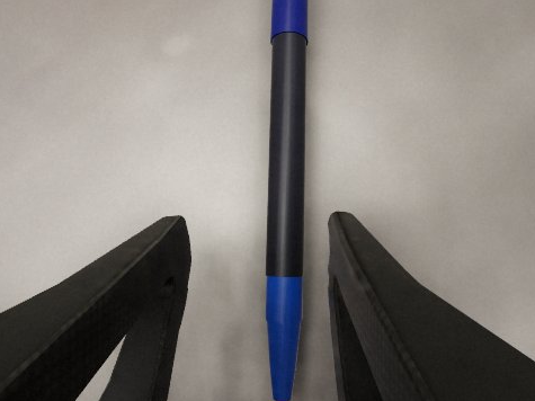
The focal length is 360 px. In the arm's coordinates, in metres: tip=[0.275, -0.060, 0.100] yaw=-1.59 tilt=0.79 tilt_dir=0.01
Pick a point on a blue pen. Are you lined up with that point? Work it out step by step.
Blue pen: pixel (292, 2)
Spot straight below the gripper: (264, 235)
Offset right in the image ≈ 0.009 m
Offset up in the image ≈ 0.068 m
Image right, in the arm's axes = (cos(yaw), sin(yaw)) = (cos(-1.59), sin(-1.59)) = (-0.019, -1.000)
Image up, in the arm's axes = (-sin(yaw), cos(yaw)) = (1.000, -0.019)
Move = offset right * image right + offset up * image up = 0.009 * (-0.019, -1.000) + 0.068 * (1.000, -0.019) = (0.068, -0.010) m
Goal = tip + move = (0.275, -0.060) + (0.068, -0.010) = (0.343, -0.070) m
Distance to move = sqrt(0.068^2 + (-0.010)^2) = 0.069 m
Lined up (within 0.02 m)? 0.069 >= 0.02, so no
